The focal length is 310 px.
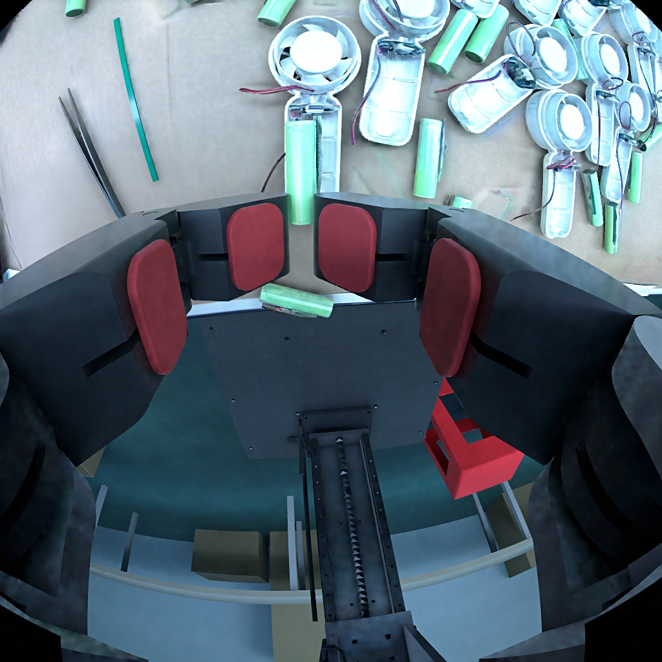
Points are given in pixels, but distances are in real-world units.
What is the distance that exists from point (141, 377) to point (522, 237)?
0.106 meters

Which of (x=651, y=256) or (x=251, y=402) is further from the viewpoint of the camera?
(x=251, y=402)

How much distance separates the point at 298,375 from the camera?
63.9 centimetres

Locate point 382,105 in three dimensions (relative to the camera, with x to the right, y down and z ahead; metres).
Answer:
(0.029, -0.127, 0.139)

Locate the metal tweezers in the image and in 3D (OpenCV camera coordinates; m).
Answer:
[108,192], at (-0.142, -0.088, 0.147)

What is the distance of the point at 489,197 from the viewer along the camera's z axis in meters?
0.181

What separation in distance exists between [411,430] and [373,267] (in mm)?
778

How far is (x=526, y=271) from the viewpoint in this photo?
1.91 inches

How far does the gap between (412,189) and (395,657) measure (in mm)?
598

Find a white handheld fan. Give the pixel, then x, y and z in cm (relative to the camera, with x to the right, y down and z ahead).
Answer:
[529, 63], at (12.1, -16.3, 10.7)

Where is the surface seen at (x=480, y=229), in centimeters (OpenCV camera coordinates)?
(4.0, -2.7, 7.3)

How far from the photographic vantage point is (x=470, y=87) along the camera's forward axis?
5.13 inches

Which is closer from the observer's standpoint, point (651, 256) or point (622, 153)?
point (622, 153)

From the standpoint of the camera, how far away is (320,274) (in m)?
0.139

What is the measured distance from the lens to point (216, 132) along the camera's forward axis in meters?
0.145

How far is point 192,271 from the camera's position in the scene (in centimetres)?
11.3

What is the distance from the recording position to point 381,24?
0.331 ft

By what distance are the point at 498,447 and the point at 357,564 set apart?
71.2cm

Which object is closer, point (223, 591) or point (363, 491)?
point (363, 491)

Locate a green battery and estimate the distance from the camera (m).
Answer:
(305,145), 0.115 m
